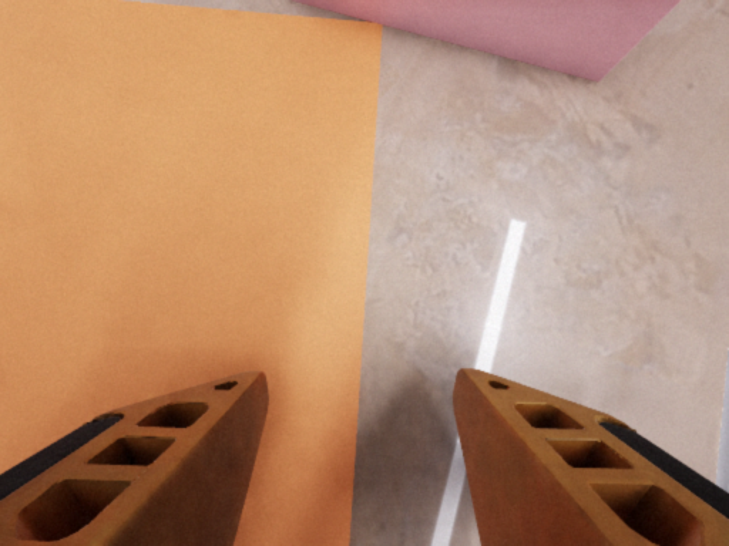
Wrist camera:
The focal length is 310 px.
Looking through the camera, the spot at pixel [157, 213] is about 116 millimeters away.
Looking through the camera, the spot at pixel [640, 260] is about 120 millimeters away.
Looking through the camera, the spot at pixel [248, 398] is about 79 millimeters away.
